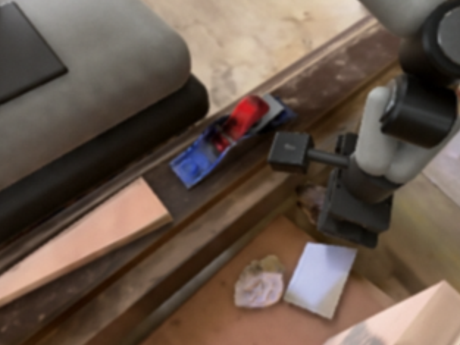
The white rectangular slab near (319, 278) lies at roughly 426 millimeters from the camera.
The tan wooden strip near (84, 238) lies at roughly 376 millimeters from the camera.
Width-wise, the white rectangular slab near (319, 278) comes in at 57 millimeters.
